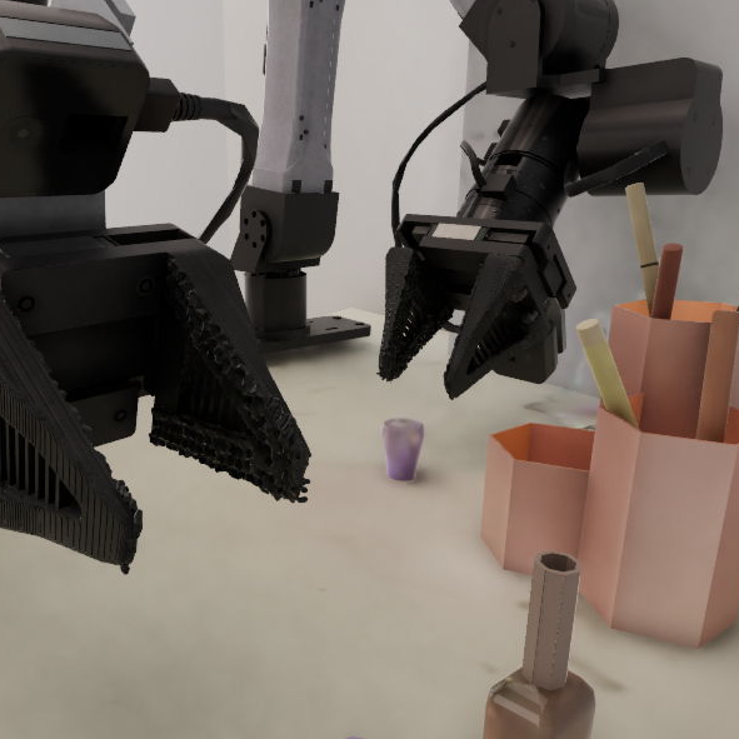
Going straight from the yellow stick seen at (x=598, y=361) to the surface at (x=433, y=627) covers 4.9 inches.
In this image, the depth of the brown pencil seen at (x=717, y=414) is roughly 11.7 inches.
In camera coordinates, the beige pencil seen at (x=649, y=274) has a depth of 14.0 inches.
From the lens, the surface at (x=361, y=341) is about 30.2 inches away.
In the real scene, the surface at (x=704, y=478) and the brown pencil seen at (x=717, y=414) are separated by 1.4 inches, point to point.
The yellow stick seen at (x=598, y=361) sits 11.5 inches from the camera.
